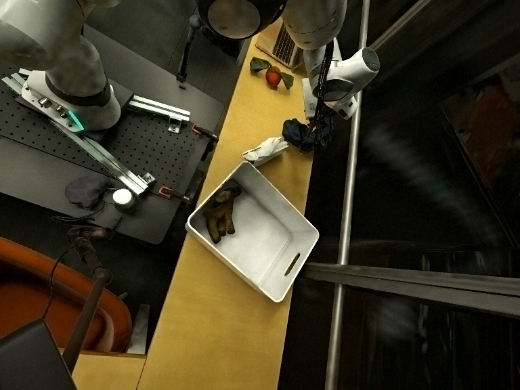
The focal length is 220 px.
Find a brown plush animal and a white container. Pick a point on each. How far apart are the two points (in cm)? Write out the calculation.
Brown plush animal: pixel (228, 197), depth ≈ 79.9 cm
White container: pixel (261, 267), depth ≈ 85.1 cm
Offset in the image plane ≈ 29.2 cm
Depth offset = 85.1 − 79.9 = 5.2 cm
Total distance = √(offset in the image plane² + depth offset²) = √(29.2² + 5.2²) = 29.7 cm
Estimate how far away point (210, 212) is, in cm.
76.5
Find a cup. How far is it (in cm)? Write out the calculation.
Pixel: (128, 202)
Edges: (114, 205), (134, 195)
Size in the image = √((134 − 114)² + (205 − 195)²) = 22 px
Actual size ≈ 6.3 cm
Depth = focal length × actual size / size in the image = 220 × 6.3 / 22 = 63.0 cm
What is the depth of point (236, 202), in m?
0.866
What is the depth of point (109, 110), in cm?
62.4
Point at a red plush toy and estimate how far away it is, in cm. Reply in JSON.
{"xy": [275, 74], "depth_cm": 101.8}
